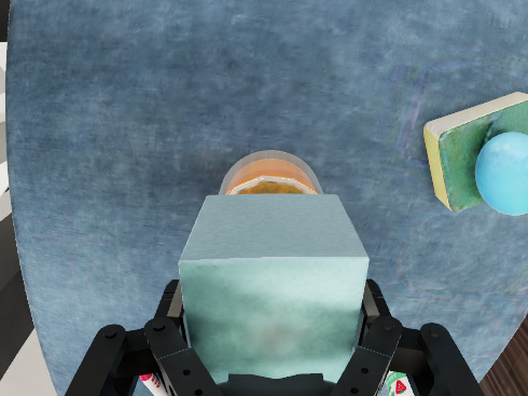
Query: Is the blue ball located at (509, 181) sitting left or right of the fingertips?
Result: Right for the blue ball located at (509, 181).
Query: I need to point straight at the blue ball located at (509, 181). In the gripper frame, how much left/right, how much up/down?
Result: The sideways and vertical offset from the gripper's axis to the blue ball located at (509, 181) is 6.2 in right and 1.6 in up.
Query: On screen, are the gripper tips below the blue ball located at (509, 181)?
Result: Yes.
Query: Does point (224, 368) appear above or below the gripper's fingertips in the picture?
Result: In the picture, point (224, 368) is below the gripper's fingertips.
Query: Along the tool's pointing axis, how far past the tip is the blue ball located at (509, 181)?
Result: The blue ball located at (509, 181) is 1.9 in ahead.
